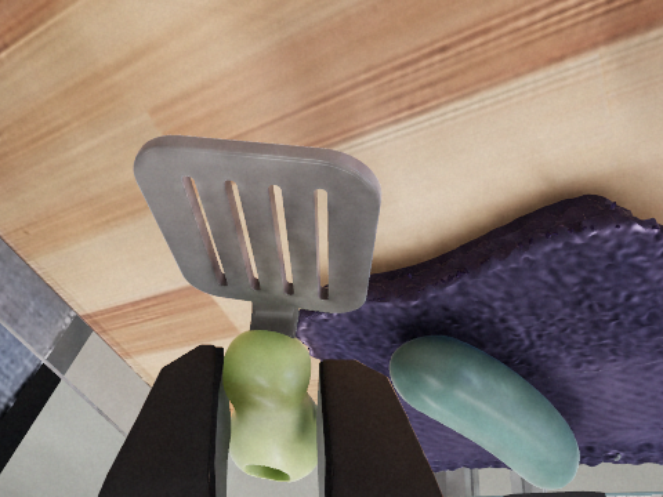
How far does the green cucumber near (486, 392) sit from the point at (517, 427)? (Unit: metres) 0.015 m.
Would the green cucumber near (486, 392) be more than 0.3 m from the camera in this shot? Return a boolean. False
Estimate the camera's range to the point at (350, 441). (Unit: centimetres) 8.2 cm.
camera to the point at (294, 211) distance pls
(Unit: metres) 0.070 m.
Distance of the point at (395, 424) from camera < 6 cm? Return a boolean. False
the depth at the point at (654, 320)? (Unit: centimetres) 13.8 cm.
